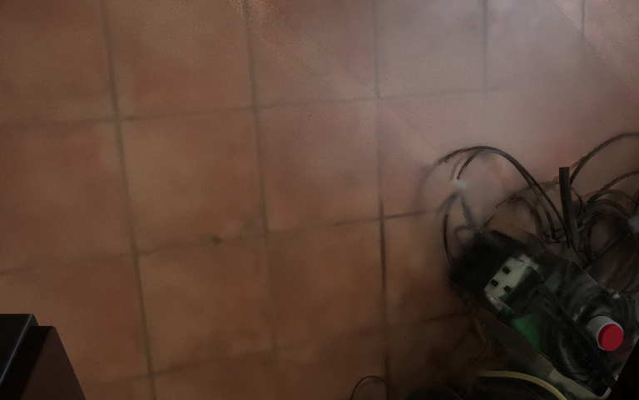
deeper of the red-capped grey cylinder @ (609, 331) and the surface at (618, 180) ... surface at (618, 180)
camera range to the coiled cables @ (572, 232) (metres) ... 1.64
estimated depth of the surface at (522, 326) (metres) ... 1.48
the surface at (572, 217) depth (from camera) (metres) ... 1.63
